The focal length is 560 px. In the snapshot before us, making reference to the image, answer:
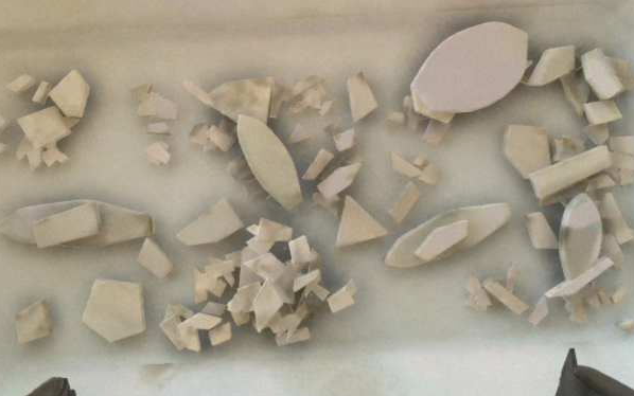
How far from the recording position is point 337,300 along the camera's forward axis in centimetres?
18.2

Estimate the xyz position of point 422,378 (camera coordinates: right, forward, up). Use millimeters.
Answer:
(34, 185, -58)

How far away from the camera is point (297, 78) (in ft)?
0.63

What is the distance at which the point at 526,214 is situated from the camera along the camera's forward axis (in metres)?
0.20

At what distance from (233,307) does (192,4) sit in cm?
9.9

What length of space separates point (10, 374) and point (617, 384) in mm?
176

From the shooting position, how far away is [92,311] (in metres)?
0.18

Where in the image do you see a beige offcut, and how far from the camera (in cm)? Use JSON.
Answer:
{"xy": [459, 228], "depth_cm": 18.9}

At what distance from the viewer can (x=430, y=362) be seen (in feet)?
0.62

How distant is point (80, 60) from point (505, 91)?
0.467 ft

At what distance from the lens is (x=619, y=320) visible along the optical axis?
201 millimetres

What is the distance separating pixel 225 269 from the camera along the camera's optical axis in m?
0.19

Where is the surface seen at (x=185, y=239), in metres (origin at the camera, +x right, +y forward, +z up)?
(-0.044, 0.185, -0.014)

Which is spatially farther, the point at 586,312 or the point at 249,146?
the point at 586,312

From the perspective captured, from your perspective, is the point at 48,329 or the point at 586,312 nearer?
the point at 48,329

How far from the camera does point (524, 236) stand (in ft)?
0.65

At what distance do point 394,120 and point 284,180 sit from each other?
4.3 centimetres

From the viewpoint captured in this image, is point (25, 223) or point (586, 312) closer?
point (25, 223)
